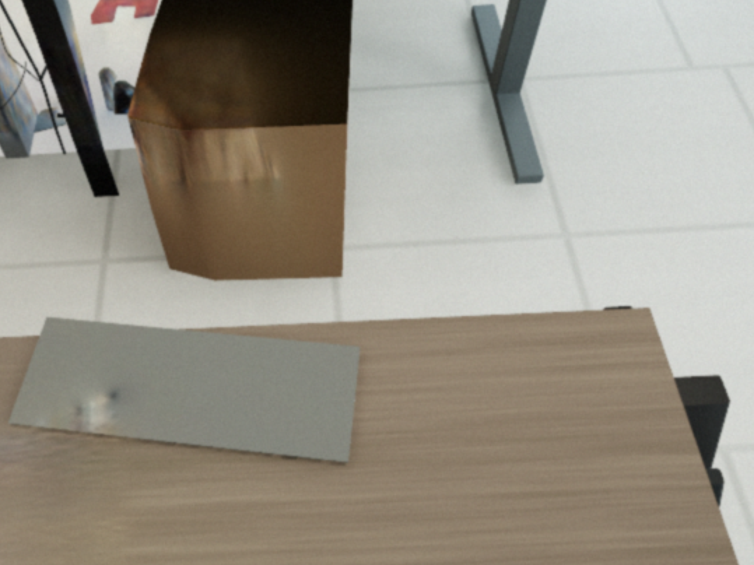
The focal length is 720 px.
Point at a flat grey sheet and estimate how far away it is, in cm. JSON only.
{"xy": [165, 385], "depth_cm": 43.0}
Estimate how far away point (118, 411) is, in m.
0.42
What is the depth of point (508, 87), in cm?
172.3
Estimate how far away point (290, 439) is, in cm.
40.8
